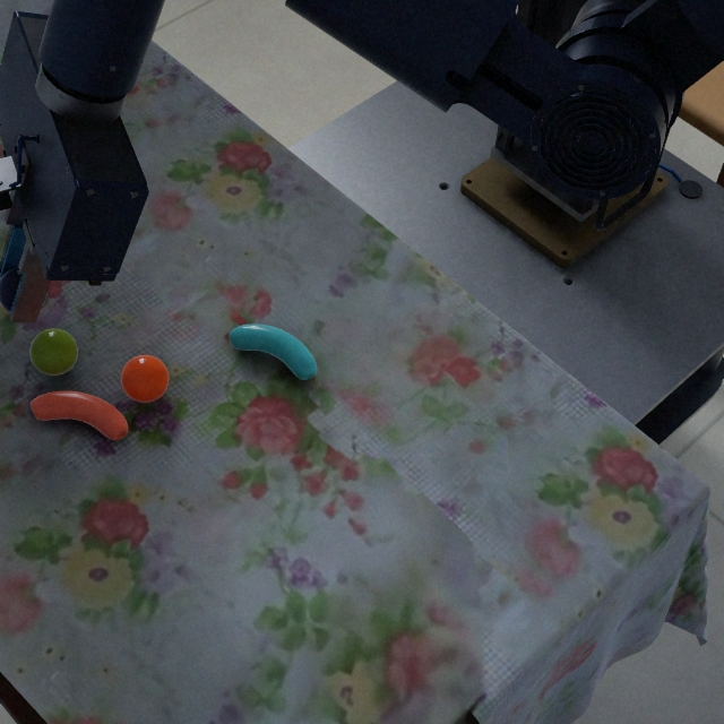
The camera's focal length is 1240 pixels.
(1) is the camera less than 5 ft away from the orange ball located at x=145, y=372
Solution: Yes.
(2) How far away does the green ball located at x=53, y=353 sit from the point where this was shot? Roughly is fine.
Solution: Maybe 3 ft.
(3) Would you say the surface at x=603, y=246 sits under 8 ft away from the camera?
Solution: Yes.
(4) Checking: how far is the surface at x=537, y=28 from my camera right now? Roughly is fine.
Solution: Estimated at 4 ft.
(5) is the camera less than 11 ft away from the surface at x=655, y=270
Solution: Yes.
(6) Where along the depth axis is the surface at x=639, y=398, counting from the camera? Roughly is fine.
Solution: 4 ft from the camera.
